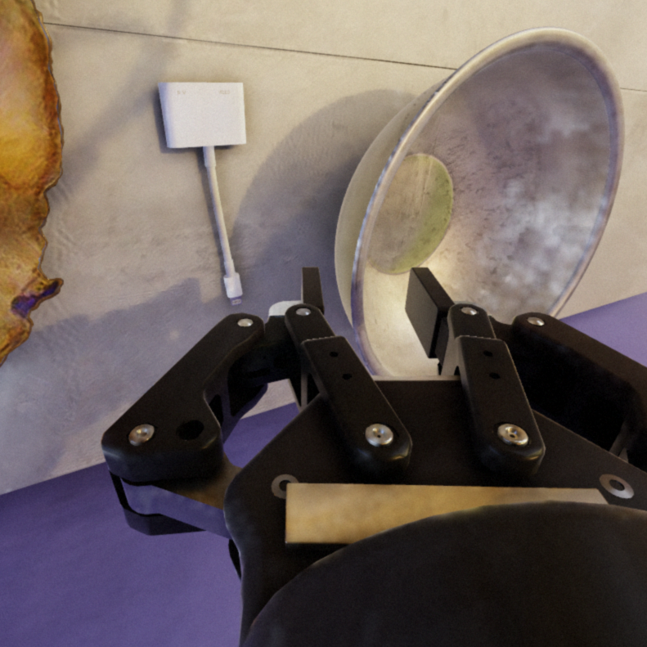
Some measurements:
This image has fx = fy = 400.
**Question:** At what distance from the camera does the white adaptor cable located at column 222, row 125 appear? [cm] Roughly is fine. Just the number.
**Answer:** 18

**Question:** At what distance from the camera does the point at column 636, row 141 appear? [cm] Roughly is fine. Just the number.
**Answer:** 38

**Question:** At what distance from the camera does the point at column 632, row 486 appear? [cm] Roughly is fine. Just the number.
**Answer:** 8

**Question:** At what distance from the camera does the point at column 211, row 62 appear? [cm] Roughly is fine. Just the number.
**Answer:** 17

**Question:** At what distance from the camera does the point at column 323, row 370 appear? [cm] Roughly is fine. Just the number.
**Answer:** 9

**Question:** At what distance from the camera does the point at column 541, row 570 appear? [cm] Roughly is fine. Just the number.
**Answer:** 4

